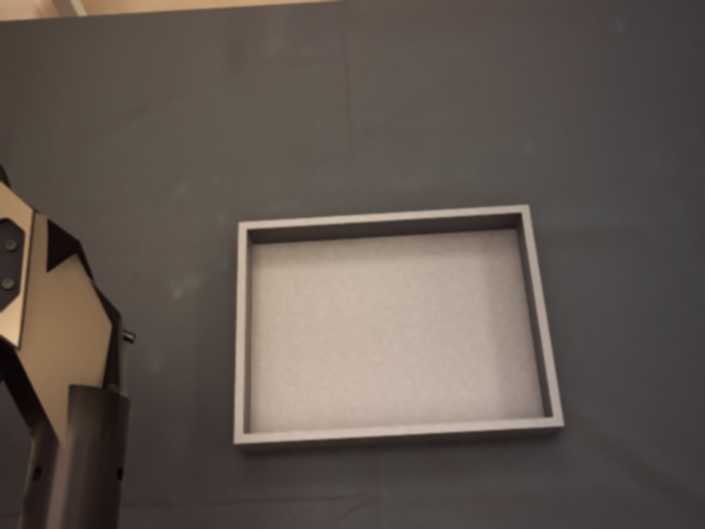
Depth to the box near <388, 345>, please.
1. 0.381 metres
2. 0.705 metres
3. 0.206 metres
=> 2
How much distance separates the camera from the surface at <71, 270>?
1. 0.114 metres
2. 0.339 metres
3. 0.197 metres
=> 2
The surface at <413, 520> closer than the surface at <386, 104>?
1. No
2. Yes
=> 2
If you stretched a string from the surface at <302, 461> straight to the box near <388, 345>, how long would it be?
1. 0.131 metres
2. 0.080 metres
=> 1
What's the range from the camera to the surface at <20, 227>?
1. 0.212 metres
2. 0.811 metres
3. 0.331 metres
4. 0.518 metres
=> 3
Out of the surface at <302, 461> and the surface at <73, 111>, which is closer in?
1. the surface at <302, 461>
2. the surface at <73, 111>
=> 1
